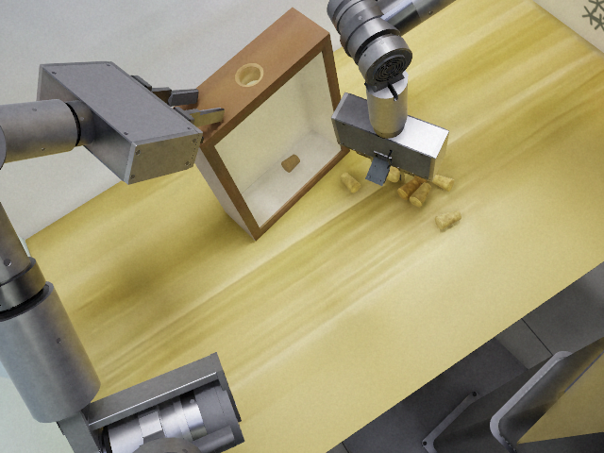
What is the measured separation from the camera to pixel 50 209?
89.9 centimetres

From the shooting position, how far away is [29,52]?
0.714m

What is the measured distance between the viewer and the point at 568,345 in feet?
4.737

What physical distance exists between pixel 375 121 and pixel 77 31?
0.424 meters

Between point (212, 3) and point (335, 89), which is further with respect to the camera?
point (212, 3)

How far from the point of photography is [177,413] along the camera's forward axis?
0.489m

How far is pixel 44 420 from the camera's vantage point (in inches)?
17.44

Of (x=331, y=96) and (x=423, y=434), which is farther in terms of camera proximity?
(x=423, y=434)

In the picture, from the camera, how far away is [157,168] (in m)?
0.512

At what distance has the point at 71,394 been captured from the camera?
441 millimetres

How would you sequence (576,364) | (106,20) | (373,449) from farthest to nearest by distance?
(373,449)
(106,20)
(576,364)

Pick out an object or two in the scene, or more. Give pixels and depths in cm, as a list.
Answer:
- brown cork (413,184): 85.0 cm
- tan cork (445,222): 81.7 cm

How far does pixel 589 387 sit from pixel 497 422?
15.49 inches

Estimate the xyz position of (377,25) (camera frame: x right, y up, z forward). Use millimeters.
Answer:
(78, 208, 552)

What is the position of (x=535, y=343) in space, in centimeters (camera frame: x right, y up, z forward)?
(63.6, -32.0, 145.6)

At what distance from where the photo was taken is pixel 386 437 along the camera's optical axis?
136.7cm

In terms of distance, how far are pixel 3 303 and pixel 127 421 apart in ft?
0.532

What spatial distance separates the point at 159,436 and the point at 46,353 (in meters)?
0.124
